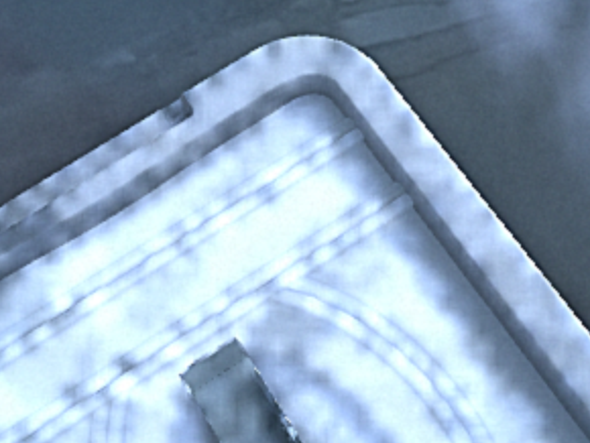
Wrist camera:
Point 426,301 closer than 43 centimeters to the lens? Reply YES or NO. YES
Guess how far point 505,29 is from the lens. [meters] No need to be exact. 0.38
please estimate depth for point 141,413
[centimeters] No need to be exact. 33
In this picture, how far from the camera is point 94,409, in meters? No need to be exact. 0.33
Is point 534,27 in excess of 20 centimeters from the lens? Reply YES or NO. YES
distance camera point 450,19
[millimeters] 380
